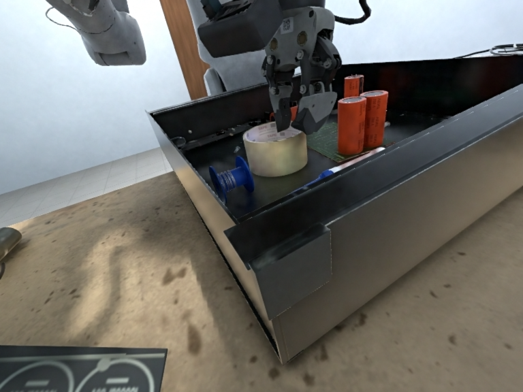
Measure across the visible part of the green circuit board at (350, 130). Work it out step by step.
Real span ≈ 8.1 cm
Edge pixels: (340, 99), (359, 155)
Span in the image = √((359 − 340)² + (155 − 99)²) = 59 px
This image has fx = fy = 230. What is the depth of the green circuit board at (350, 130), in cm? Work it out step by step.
Depth = focal length × real span ÷ span in the image = 230 × 8.1 ÷ 59 = 31.6 cm
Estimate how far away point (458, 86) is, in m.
0.366
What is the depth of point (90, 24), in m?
0.404
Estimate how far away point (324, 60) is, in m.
0.236
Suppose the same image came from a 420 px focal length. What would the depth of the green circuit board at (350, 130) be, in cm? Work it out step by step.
Depth = focal length × real span ÷ span in the image = 420 × 8.1 ÷ 59 = 57.7 cm
